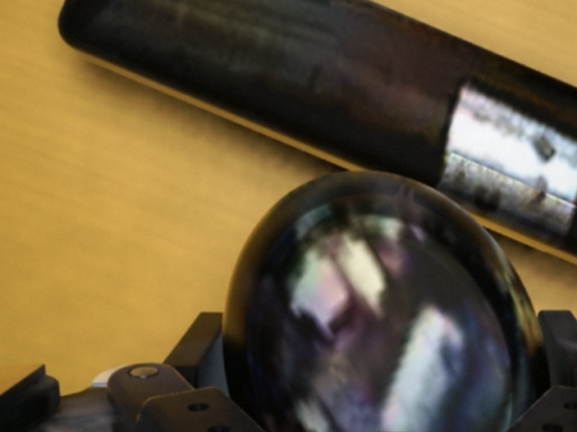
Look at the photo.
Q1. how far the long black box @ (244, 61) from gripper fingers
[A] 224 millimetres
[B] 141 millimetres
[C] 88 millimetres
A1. C

